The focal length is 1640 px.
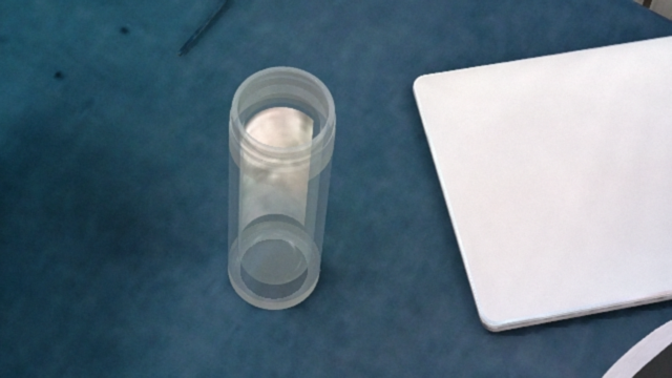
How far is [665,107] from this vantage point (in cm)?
118.7

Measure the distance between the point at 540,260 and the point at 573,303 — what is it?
3.8cm

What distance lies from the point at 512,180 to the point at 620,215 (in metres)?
0.078

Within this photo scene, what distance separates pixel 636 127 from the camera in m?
1.176

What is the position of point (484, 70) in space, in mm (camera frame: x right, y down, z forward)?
(108, -86, 1195)

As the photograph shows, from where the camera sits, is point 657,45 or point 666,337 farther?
point 657,45

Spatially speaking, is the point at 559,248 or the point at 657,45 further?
the point at 657,45

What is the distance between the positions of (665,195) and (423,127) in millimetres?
176

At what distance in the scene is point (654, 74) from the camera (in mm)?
1201

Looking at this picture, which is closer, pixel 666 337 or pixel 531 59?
pixel 666 337

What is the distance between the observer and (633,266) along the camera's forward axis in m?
1.119

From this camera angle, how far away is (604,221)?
3.725ft

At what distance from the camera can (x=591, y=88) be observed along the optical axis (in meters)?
1.192

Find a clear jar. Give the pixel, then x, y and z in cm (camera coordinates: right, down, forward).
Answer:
[273, 230], at (-3.8, 2.6, 101.1)

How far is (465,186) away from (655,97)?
163 mm

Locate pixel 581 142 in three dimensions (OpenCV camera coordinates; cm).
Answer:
(17.4, -3.3, 116.8)

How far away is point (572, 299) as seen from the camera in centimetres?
110.3

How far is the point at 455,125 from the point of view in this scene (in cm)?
116.9
